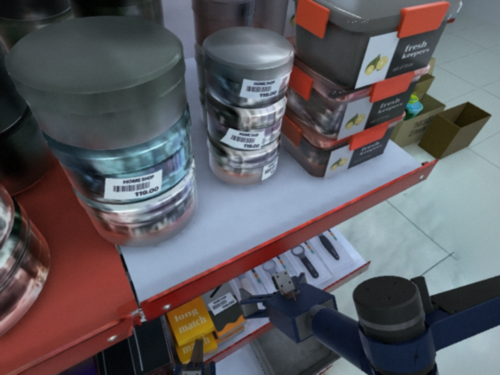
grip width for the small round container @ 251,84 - 9.9 centimetres.
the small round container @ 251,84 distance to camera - 33.1 centimetres.
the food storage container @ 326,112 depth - 39.6 centimetres.
